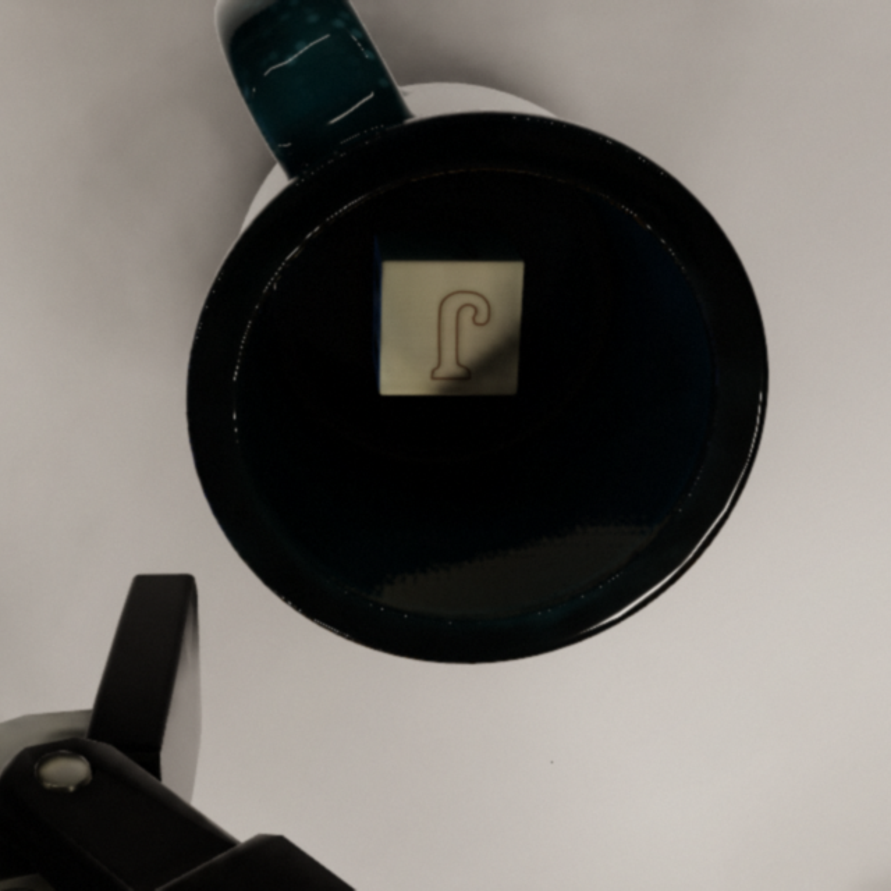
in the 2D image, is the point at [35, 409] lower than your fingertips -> Nope.
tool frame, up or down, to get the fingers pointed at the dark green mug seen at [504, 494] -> down
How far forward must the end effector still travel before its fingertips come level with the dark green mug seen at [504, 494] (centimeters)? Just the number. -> 13.0
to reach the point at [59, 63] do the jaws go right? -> Nope.
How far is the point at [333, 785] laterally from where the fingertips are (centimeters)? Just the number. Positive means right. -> -2.1
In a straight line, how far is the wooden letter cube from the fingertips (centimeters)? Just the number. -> 12.5
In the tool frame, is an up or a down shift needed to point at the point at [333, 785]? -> down
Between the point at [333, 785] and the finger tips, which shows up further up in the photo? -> The finger tips.
